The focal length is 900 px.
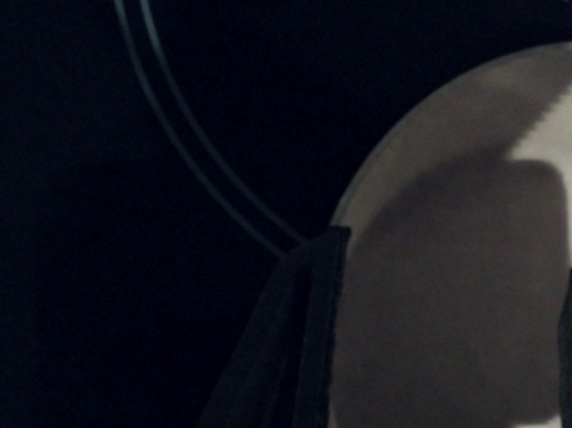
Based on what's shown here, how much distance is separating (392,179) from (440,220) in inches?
1.11

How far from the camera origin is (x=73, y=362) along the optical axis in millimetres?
192

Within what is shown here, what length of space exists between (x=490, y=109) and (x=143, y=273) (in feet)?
0.266

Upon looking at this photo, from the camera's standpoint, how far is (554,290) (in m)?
0.204

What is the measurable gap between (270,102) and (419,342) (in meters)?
0.064

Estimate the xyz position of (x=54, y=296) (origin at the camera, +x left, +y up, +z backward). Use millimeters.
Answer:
(49, -18, -194)

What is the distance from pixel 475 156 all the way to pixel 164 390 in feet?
0.285

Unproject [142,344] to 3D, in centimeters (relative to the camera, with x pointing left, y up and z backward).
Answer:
(3.1, -2.8, -19.4)

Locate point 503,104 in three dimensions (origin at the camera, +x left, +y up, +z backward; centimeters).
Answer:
(-4.4, 2.2, -18.0)

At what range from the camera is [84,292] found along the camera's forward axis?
0.194 metres

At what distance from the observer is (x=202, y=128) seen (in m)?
0.204

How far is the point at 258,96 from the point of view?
20.6 cm

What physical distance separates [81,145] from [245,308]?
0.050 metres

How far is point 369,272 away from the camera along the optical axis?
200mm

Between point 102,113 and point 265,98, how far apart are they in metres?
0.036

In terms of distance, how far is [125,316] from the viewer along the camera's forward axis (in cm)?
19.5

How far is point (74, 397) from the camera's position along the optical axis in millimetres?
190

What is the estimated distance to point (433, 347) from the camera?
7.82 inches
